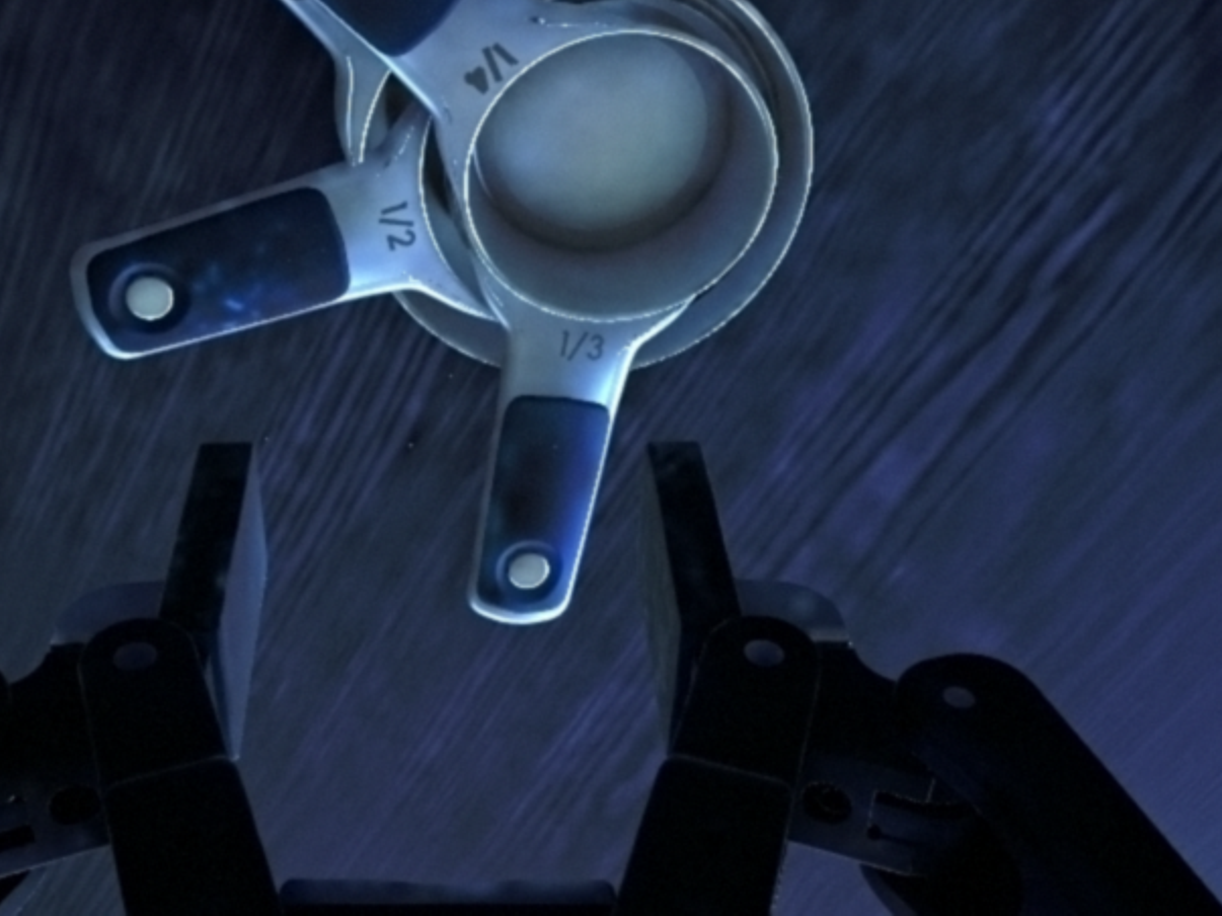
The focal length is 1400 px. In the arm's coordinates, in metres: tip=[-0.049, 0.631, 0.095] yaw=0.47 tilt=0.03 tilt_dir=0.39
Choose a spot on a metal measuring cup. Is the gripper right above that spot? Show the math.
Metal measuring cup: at (250, 264)
Spot straight below the gripper: (434, 141)
Gap right in the image: about -0.036 m
Gap up in the image: about -0.007 m
Image right, in the arm's axes = (cos(yaw), sin(yaw)) = (cos(0.47), sin(0.47)) = (0.892, 0.453)
Image up, in the arm's axes = (-sin(yaw), cos(yaw)) = (-0.453, 0.892)
Move = gap right * image right + gap up * image up = -0.036 * (0.892, 0.453) + (-0.007) * (-0.453, 0.892) = (-0.029, -0.023) m
Target = tip + move = (-0.049, 0.631) + (-0.029, -0.023) = (-0.078, 0.608) m
Distance to move = sqrt((-0.029)^2 + (-0.023)^2) = 0.037 m
Lined up (within 0.02 m)? 0.037 >= 0.02, so no
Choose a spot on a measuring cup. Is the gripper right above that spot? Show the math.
Measuring cup: at (578, 386)
Spot straight below the gripper: (434, 141)
Gap right in the image: about 0.029 m
Gap up in the image: about -0.038 m
Image right, in the arm's axes = (cos(yaw), sin(yaw)) = (cos(0.47), sin(0.47)) = (0.892, 0.453)
Image up, in the arm's axes = (-sin(yaw), cos(yaw)) = (-0.453, 0.892)
Move = gap right * image right + gap up * image up = 0.029 * (0.892, 0.453) + (-0.038) * (-0.453, 0.892) = (0.043, -0.021) m
Target = tip + move = (-0.049, 0.631) + (0.043, -0.021) = (-0.006, 0.610) m
Distance to move = sqrt(0.043^2 + (-0.021)^2) = 0.048 m
Lined up (within 0.02 m)? 0.048 >= 0.02, so no
